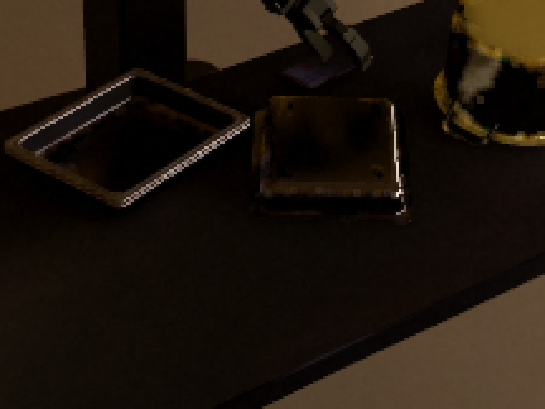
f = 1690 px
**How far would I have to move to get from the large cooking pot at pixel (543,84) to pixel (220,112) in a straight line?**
0.54 m

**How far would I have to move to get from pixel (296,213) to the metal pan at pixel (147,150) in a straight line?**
0.30 m

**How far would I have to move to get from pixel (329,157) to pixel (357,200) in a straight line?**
0.10 m

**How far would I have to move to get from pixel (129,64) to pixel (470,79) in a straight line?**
0.79 m

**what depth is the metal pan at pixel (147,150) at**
2.82 m

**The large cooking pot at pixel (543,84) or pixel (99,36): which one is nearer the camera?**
the large cooking pot at pixel (543,84)

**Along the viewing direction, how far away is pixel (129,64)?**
3.33 m

